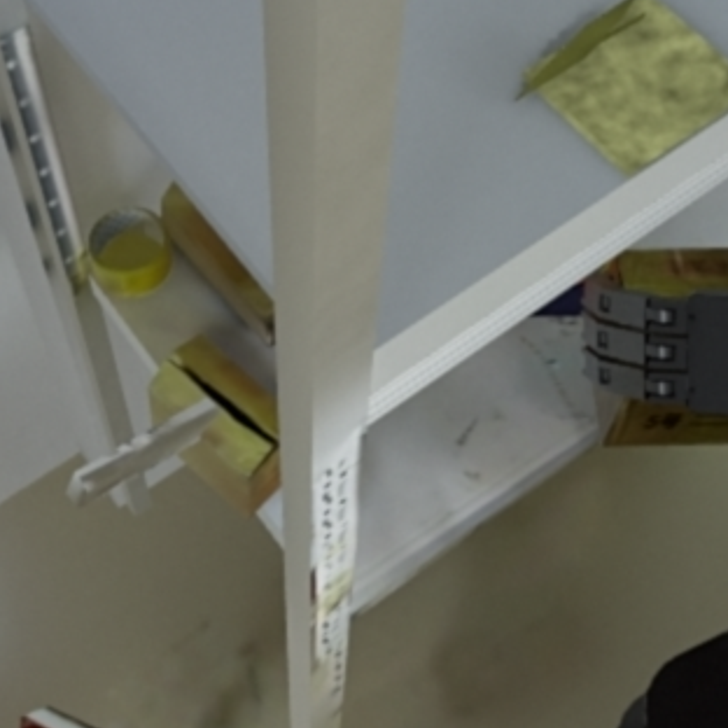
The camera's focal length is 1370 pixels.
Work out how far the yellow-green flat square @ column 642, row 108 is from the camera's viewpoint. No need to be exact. 41 inches.
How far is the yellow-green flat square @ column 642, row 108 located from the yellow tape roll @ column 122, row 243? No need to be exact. 27 inches.
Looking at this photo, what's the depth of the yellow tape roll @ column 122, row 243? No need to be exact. 60 inches.
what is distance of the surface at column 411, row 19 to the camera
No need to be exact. 42 inches.
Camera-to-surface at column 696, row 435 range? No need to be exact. 54 inches.
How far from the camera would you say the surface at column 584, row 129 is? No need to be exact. 41 inches.
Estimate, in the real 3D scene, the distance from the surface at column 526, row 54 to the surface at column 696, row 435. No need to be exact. 19 inches.
